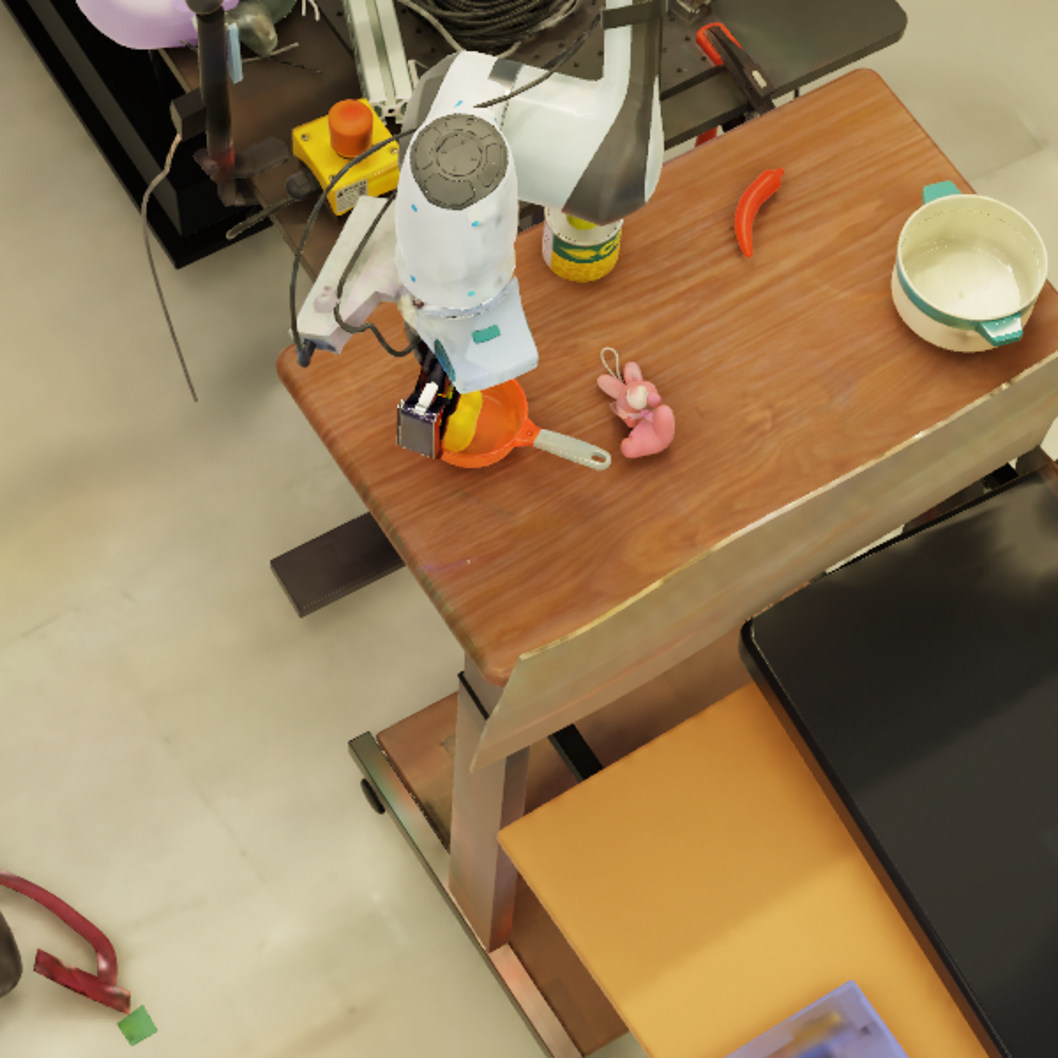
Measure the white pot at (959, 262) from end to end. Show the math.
Real span ≈ 13.4 cm
Edge pixels: (937, 345), (996, 199)
Apparent span = √((996 − 937)² + (345 − 199)²) = 157 px
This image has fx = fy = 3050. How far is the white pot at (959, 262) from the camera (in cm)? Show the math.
Depth = focal length × real span ÷ apparent span = 3050 × 13.4 ÷ 157 = 260.3 cm
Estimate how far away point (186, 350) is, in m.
3.373
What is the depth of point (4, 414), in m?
3.316
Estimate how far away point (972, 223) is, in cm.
256.8
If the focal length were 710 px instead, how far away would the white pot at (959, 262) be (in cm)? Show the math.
Depth = focal length × real span ÷ apparent span = 710 × 13.4 ÷ 157 = 60.6 cm
